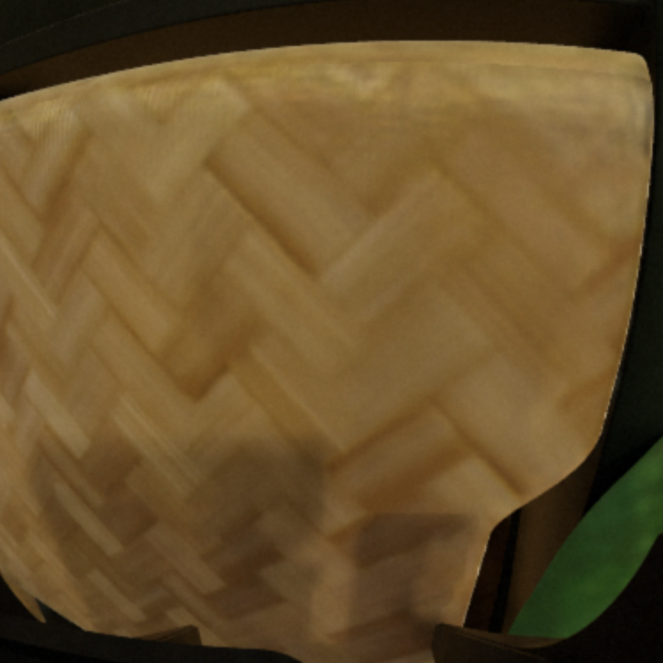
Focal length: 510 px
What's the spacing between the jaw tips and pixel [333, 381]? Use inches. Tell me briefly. Straight-line range from the fingertips to pixel [333, 381]: 3.3 inches.
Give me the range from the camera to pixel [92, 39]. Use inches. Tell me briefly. The distance between the lens and pixel [92, 39] is 6.8 inches.
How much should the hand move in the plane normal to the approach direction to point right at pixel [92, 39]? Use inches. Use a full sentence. Move the gripper 3.5 inches to the left and 7.7 inches up.
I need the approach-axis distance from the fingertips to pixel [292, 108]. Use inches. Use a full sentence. The gripper's remaining advance to be level with pixel [292, 108] is 0.4 inches.
